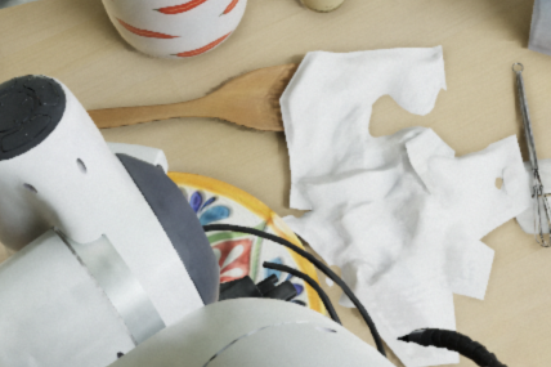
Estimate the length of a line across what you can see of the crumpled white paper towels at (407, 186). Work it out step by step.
Actual span ≈ 24.0 cm
Edges: (302, 61), (487, 282)
Span in pixels = √((487 − 302)² + (282 − 61)²) = 288 px
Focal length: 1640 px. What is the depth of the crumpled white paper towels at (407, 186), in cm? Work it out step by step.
Depth = focal length × actual span / span in pixels = 1640 × 24.0 / 288 = 136.7 cm
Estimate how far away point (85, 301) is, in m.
0.888
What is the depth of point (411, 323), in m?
1.312
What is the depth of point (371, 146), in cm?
139.5
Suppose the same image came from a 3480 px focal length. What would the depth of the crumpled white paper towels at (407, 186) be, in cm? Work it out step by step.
Depth = focal length × actual span / span in pixels = 3480 × 24.0 / 288 = 290.0 cm
